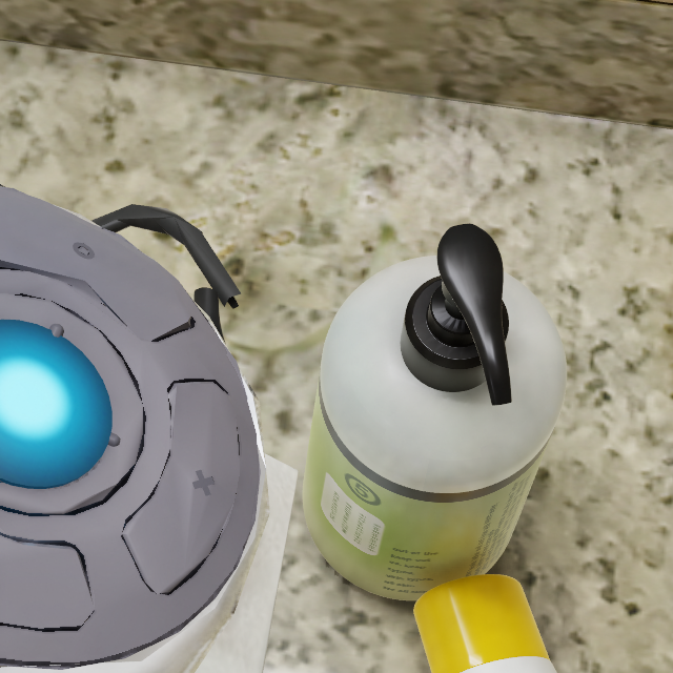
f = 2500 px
Please report the distance between the lens and pixel (x=342, y=478). Reply in plain English.
From the lens, pixel (x=342, y=478) is about 0.697 meters away.
I'm wondering how far pixel (x=342, y=478) is from pixel (x=634, y=159). Reply in plain English.
The direct distance between pixel (x=634, y=159) and pixel (x=342, y=478) works out to 0.191 meters.
depth of pixel (x=200, y=224)
Reply in plain English.
As far as I can tell, pixel (x=200, y=224) is 0.811 meters from the camera.
What's the range from the camera to pixel (x=312, y=452)? Reply in plain English.
From where the picture was taken, pixel (x=312, y=452) is about 0.722 meters away.
Measure pixel (x=312, y=452) to pixel (x=672, y=449), straight line. Reply in plain English.
Straight-line distance, pixel (x=312, y=452) to pixel (x=672, y=449): 0.133 meters.
Distance of pixel (x=649, y=96) from the lens? Reply in plain English.
From where the picture was taken, pixel (x=649, y=96) is about 0.815 meters away.
please estimate depth for pixel (x=672, y=449)
Reply in plain English.
Pixel (x=672, y=449) is at a depth of 0.791 meters.
